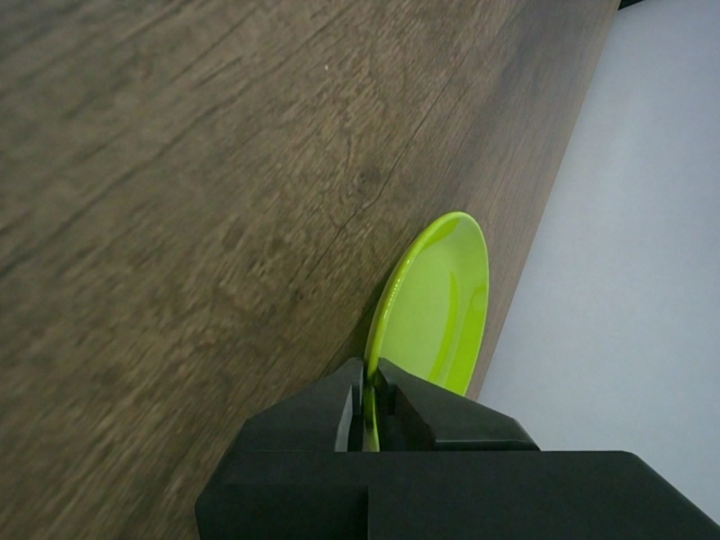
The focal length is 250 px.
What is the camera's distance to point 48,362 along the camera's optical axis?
0.197 feet

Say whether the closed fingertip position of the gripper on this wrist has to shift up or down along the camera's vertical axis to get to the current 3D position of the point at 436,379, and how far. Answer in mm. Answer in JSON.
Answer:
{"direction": "down", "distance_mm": 35}

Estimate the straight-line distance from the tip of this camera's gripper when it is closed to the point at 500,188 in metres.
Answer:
0.226

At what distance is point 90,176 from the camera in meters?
0.060

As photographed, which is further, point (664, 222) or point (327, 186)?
point (664, 222)

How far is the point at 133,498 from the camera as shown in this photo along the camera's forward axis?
7.6 cm

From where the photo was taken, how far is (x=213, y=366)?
8.7cm

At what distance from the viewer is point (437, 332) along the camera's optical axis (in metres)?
0.178

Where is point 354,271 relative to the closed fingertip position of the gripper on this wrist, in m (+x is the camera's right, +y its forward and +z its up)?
(-0.007, 0.007, 0.047)

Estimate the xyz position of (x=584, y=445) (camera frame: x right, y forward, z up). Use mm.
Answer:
(240, 269, -188)

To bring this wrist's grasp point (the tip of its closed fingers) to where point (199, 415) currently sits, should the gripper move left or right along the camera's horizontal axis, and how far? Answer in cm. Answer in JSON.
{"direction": "left", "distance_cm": 5.9}

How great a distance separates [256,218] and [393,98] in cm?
9.4

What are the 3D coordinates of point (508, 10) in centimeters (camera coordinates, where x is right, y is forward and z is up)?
(11.6, 19.7, 20.4)

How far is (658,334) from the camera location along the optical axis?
0.282 meters

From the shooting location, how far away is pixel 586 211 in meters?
0.395

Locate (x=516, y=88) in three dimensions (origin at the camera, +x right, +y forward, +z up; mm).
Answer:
(146, 235, 170)

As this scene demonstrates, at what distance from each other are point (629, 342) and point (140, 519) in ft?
1.433

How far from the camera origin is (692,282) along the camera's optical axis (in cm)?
28.9

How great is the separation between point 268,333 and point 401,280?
0.057 meters

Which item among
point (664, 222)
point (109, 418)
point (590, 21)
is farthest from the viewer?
point (590, 21)

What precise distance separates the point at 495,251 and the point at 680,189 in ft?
1.039

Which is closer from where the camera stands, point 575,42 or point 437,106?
point 437,106

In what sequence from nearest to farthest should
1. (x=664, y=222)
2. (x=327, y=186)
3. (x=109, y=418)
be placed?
(x=109, y=418)
(x=327, y=186)
(x=664, y=222)

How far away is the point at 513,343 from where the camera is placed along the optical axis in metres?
0.355

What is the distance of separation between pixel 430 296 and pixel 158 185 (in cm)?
14.2

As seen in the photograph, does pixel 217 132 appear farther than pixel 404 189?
No

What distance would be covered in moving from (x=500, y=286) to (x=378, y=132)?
25.3 centimetres
